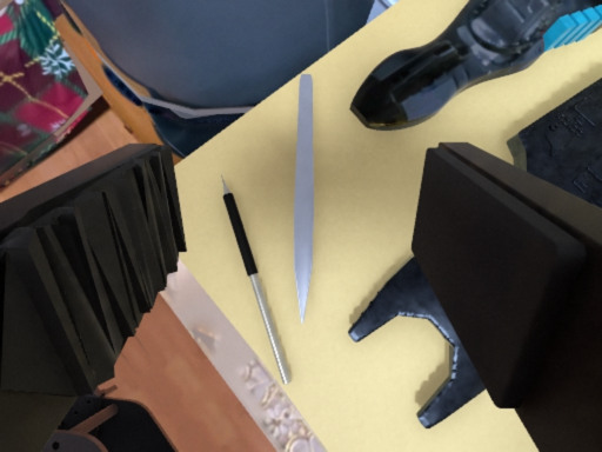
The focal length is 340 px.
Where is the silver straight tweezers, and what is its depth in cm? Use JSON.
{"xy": [305, 94], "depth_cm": 21.3}
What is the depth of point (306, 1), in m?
0.332
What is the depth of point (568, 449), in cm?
3.9
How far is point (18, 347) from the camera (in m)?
0.040
